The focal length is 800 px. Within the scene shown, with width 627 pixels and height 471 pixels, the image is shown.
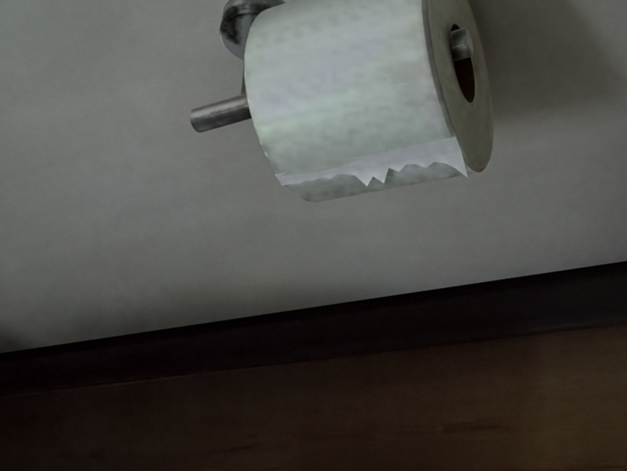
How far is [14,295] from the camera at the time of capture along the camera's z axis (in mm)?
935

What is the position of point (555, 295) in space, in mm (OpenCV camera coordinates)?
(237, 59, 789)

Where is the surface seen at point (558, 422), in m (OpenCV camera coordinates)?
(0.249, 0.190, 0.814)

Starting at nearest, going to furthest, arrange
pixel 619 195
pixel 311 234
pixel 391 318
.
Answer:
pixel 619 195
pixel 311 234
pixel 391 318

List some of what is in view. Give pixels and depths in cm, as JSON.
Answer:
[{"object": "toilet paper roll", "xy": [352, 102], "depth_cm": 41.7}]

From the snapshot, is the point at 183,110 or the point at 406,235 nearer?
the point at 183,110

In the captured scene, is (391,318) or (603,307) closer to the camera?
(603,307)

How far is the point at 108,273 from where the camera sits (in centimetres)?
86.4

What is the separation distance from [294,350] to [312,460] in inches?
5.15

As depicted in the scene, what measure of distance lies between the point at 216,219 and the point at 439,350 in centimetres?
32.4

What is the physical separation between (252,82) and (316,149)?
0.051 metres

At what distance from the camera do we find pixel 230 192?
27.79 inches

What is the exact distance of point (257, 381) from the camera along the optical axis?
1.017 meters

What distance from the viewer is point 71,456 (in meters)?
1.104

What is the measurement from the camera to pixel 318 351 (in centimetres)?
96.6

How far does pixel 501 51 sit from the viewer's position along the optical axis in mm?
531

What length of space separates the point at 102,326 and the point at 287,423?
25.8cm

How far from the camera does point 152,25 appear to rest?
21.20 inches
